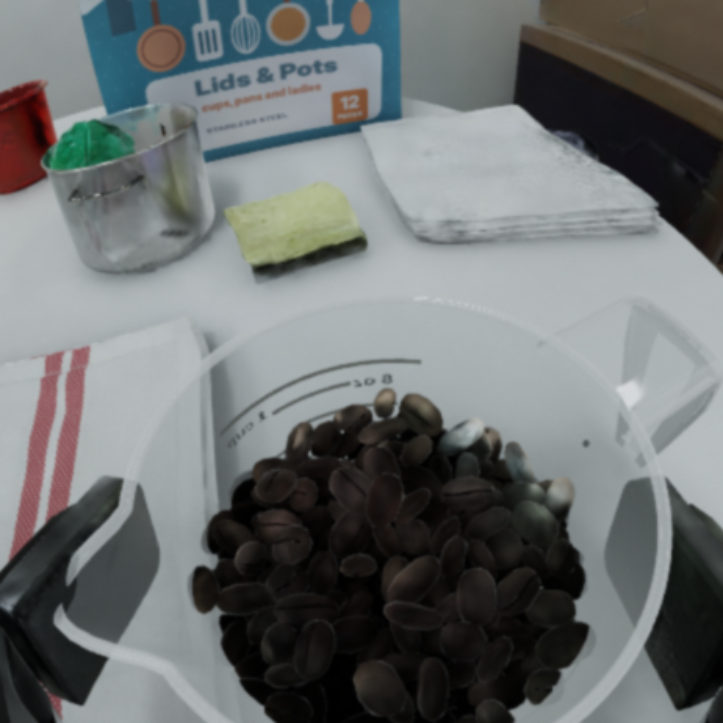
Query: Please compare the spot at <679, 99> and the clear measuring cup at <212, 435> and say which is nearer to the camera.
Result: The clear measuring cup at <212, 435>, by the look of it.
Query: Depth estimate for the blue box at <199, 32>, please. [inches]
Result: Estimated at 10.6 in.
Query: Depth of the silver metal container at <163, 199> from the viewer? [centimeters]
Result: Estimated at 22.8 cm.
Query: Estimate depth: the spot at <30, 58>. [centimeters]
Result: Estimated at 55.5 cm.
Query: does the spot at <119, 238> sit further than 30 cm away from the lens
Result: no
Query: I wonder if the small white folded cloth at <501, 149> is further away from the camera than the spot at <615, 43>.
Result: no
